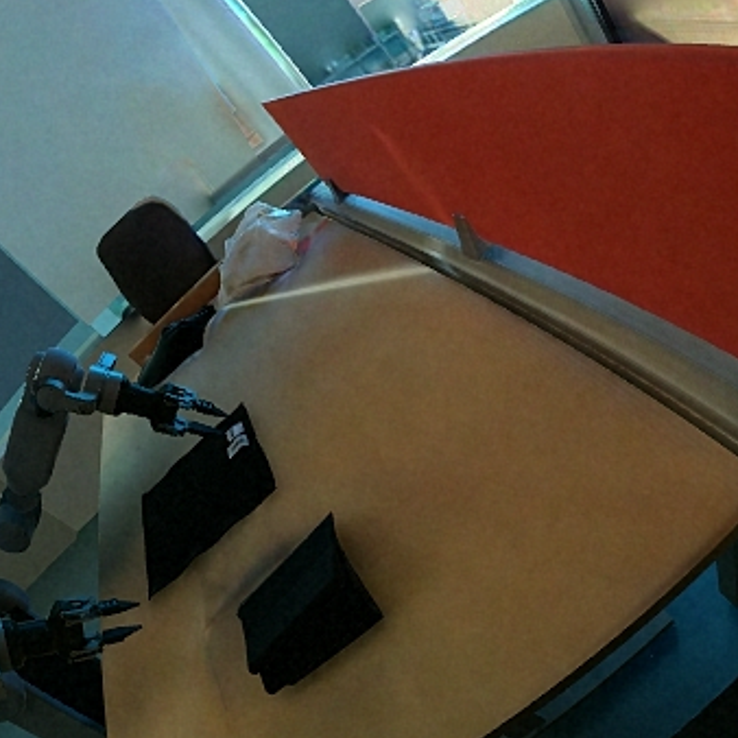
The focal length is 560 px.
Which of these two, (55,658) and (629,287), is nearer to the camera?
(629,287)

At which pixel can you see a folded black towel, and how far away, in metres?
(295, 581), 0.629 metres

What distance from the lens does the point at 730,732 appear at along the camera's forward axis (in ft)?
1.342

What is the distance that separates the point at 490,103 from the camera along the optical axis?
1.759 feet

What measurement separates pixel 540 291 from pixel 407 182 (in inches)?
13.57

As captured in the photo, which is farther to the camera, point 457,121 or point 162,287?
point 162,287

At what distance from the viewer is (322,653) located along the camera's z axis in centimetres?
56.3

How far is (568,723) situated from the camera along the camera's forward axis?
38.65 inches

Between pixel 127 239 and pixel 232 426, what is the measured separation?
1.060 m

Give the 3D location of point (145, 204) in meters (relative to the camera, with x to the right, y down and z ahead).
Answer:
(-0.738, -0.569, 1.741)

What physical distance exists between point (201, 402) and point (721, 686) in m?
1.152

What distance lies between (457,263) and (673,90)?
2.099ft

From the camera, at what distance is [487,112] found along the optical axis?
0.554 m

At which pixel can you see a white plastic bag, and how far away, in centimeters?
(260, 241), 150.8 centimeters

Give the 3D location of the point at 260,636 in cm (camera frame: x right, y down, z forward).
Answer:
(-12.6, 30.6, 58.9)

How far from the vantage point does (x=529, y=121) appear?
502mm

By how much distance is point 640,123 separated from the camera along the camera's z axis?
37.0 centimetres

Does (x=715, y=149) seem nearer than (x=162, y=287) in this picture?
Yes

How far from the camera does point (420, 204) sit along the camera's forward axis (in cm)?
99.2
